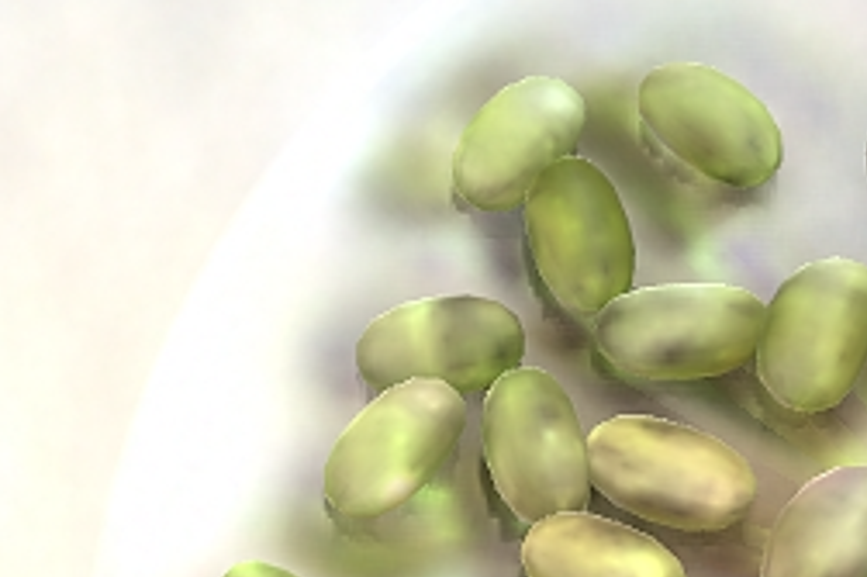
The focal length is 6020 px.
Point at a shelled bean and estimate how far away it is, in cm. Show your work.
Pixel: (820, 371)
Opposite edges: (792, 407), (841, 259)
Size in the image = √((841 - 792)² + (407 - 259)²) = 156 px
Physical size ≈ 1.1 cm
Distance = focal length × physical size / size in the image = 6020 × 1.1 / 156 = 42.4 cm
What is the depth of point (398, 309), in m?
0.422
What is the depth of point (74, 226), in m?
0.420
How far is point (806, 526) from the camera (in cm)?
41.1
